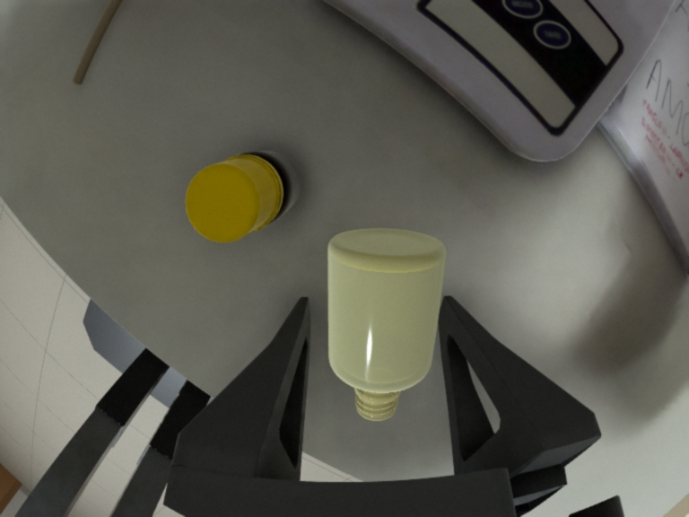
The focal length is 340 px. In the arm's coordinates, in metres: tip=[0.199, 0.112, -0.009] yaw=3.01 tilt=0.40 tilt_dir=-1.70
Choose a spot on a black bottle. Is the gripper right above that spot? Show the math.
Black bottle: pixel (292, 176)
Where the gripper would land: (374, 300)
Error right in the picture: about -0.029 m
Error up in the picture: about 0.052 m
Picture right, in the arm's axes = (cos(yaw), sin(yaw)) = (cos(3.01), sin(3.01)) = (-0.991, 0.131)
Picture up, in the arm's axes = (-sin(yaw), cos(yaw)) = (-0.131, -0.991)
Move = error right * picture right + error up * picture up = -0.029 * (-0.991, 0.131) + 0.052 * (-0.131, -0.991) = (0.022, -0.055) m
New position = tip + move = (0.199, 0.112) + (0.022, -0.055) = (0.221, 0.057) m
Distance to move = sqrt(0.022^2 + (-0.055)^2) = 0.059 m
Lined up (within 0.02 m)? 0.059 >= 0.02, so no
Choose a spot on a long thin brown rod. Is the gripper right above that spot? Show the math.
Long thin brown rod: pixel (114, 6)
Where the gripper would land: (374, 300)
Error right in the picture: about -0.113 m
Error up in the picture: about 0.134 m
Picture right, in the arm's axes = (cos(yaw), sin(yaw)) = (cos(3.01), sin(3.01)) = (-0.991, 0.131)
Picture up, in the arm's axes = (-sin(yaw), cos(yaw)) = (-0.131, -0.991)
Move = error right * picture right + error up * picture up = -0.113 * (-0.991, 0.131) + 0.134 * (-0.131, -0.991) = (0.094, -0.148) m
New position = tip + move = (0.199, 0.112) + (0.094, -0.148) = (0.293, -0.036) m
Distance to move = sqrt(0.094^2 + (-0.148)^2) = 0.175 m
Lined up (within 0.02 m)? 0.175 >= 0.02, so no
